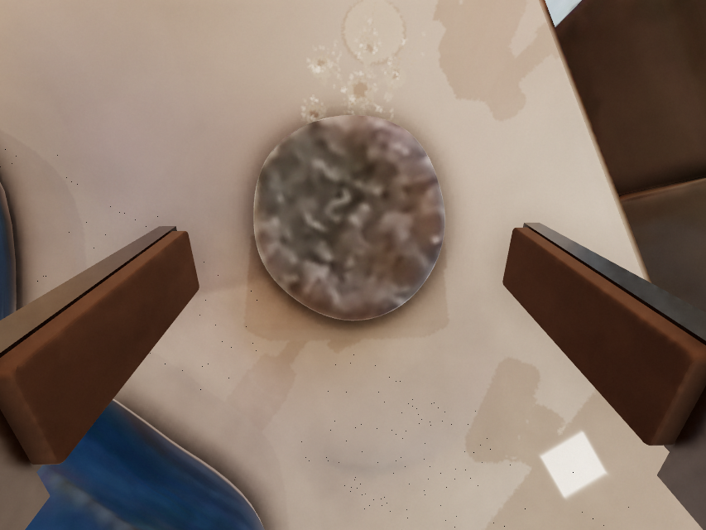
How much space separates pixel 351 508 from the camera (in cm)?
12.6

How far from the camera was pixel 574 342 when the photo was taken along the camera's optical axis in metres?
0.06

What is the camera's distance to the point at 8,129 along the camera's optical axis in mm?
115

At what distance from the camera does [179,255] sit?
0.245ft

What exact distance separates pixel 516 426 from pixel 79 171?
0.17 meters

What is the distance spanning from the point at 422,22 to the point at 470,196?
6.0 cm

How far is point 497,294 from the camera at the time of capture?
0.402 ft

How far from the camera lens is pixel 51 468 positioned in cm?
8.7

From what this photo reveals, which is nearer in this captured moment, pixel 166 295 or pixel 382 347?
pixel 166 295

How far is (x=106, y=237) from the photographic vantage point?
0.386 ft

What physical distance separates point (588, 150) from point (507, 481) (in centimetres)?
12.2

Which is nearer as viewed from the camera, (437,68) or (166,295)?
(166,295)

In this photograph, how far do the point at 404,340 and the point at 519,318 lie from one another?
0.04m

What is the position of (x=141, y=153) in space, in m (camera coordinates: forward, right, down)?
(0.116, -0.070, -0.037)

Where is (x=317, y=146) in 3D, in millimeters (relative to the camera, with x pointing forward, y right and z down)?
(110, -11, -37)

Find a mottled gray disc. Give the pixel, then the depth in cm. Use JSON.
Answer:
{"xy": [349, 172], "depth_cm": 11.0}

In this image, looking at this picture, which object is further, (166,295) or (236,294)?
(236,294)

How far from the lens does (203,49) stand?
115 millimetres
